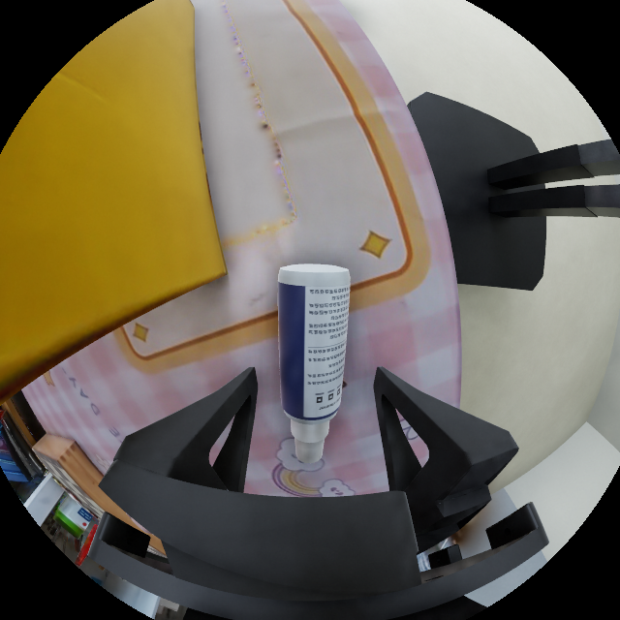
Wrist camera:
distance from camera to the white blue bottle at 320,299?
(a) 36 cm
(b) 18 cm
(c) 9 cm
(c) 9 cm
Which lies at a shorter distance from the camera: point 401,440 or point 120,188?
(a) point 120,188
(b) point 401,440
(a) point 120,188
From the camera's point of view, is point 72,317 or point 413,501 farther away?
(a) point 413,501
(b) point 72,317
(a) point 413,501
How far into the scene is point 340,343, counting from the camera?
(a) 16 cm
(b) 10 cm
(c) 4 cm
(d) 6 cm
(b) 10 cm
